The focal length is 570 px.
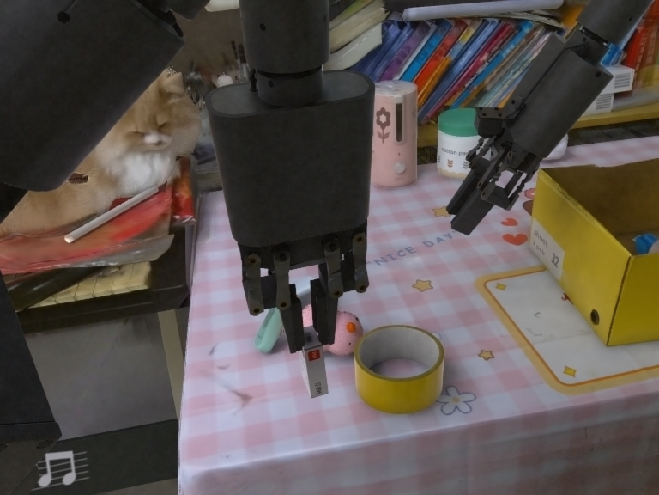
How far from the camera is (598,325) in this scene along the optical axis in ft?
2.02

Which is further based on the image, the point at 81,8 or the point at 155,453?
the point at 155,453

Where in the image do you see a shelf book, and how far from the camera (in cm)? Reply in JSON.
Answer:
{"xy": [447, 40], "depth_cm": 102.5}

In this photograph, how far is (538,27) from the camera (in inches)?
41.31

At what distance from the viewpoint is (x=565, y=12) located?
106.8 centimetres

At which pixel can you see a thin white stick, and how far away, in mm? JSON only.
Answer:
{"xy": [77, 231], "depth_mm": 756}

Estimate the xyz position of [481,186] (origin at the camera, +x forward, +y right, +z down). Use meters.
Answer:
(0.595, 0.160, -0.064)

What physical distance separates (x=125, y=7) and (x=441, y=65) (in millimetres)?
919

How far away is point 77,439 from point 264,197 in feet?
2.84

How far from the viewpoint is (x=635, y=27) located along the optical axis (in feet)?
3.49

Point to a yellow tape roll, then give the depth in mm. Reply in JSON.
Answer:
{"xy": [374, 389], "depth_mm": 541}

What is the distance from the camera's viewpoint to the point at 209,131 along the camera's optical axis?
3.599 feet

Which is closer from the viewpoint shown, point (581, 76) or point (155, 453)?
point (581, 76)

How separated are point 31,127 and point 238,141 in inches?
4.49

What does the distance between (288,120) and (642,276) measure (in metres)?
0.42

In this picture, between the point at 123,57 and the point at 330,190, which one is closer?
the point at 123,57

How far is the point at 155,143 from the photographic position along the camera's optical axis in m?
0.82

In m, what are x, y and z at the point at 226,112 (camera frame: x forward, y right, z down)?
(0.310, -0.056, -0.074)

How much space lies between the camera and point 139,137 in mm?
822

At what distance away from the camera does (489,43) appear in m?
1.04

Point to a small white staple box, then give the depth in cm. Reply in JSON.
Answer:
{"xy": [313, 354], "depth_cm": 45.4}
